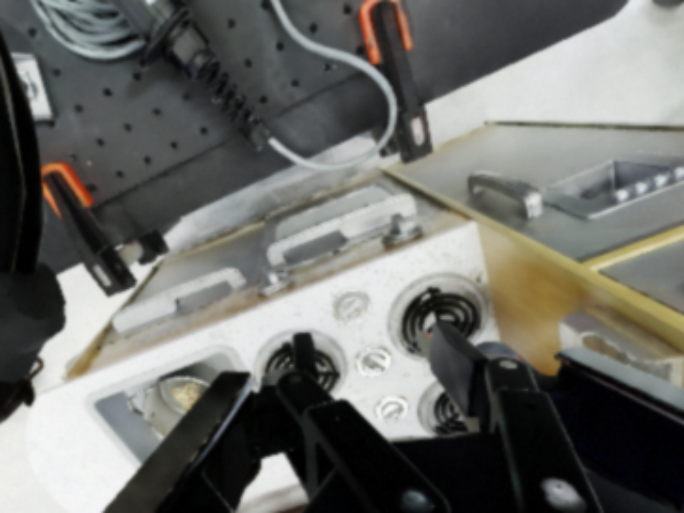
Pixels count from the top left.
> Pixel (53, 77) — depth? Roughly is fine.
28 centimetres
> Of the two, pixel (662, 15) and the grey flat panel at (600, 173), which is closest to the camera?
The grey flat panel at (600, 173)
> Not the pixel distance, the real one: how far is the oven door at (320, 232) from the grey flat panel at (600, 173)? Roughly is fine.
36 centimetres
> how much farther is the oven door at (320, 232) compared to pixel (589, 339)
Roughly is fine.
27 centimetres
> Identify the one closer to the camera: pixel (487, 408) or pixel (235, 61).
Pixel (487, 408)
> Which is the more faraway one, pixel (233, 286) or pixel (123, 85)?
Pixel (233, 286)
